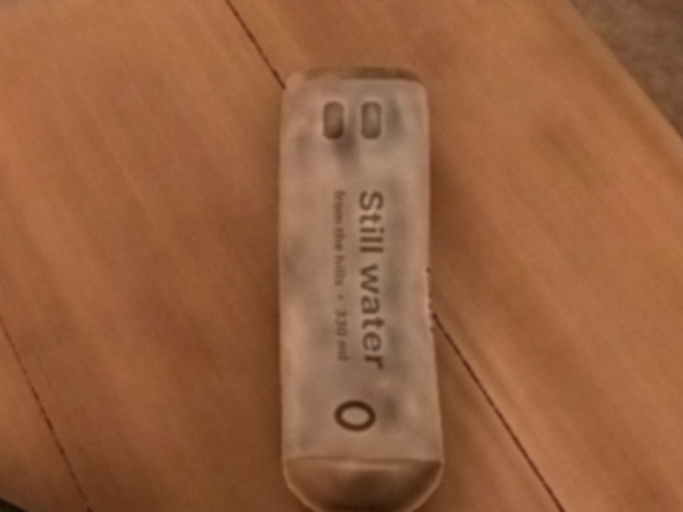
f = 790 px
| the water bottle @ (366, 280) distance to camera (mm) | 276 |
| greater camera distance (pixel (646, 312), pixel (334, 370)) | pixel (646, 312) |
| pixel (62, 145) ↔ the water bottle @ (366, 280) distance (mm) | 159 |
